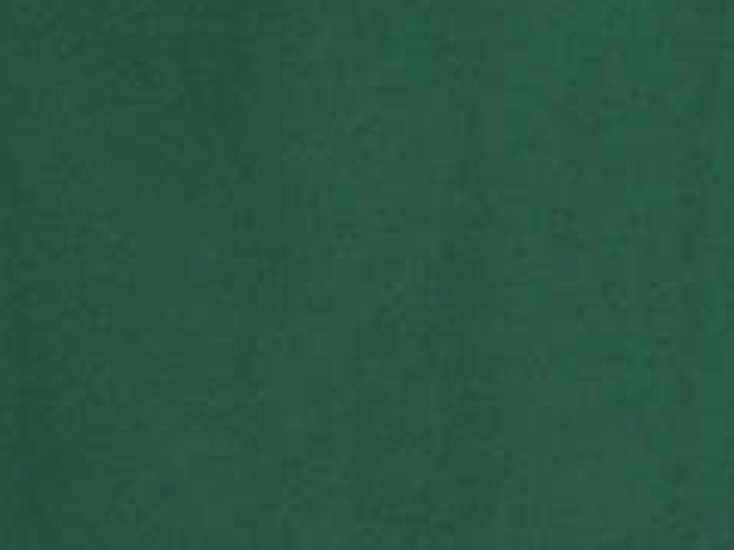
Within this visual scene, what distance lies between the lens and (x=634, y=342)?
0.266 feet

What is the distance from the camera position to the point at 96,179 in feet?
0.252

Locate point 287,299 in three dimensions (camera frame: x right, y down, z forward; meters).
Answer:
(-0.003, 0.001, 0.081)

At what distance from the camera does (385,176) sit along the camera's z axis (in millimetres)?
79

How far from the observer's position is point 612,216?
0.079 metres

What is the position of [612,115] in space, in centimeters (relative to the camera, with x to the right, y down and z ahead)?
(0.9, -0.6, 7.7)

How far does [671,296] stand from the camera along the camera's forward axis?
0.080 metres

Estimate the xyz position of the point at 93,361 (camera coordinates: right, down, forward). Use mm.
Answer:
(-10, 3, 80)

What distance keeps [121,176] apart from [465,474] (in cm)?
1.9

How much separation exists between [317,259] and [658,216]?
0.013 metres

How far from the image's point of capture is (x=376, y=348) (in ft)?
0.270

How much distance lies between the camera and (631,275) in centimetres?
8.0

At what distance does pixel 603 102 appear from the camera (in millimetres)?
77

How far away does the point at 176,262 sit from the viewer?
0.079 meters

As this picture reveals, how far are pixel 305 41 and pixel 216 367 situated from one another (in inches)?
0.53
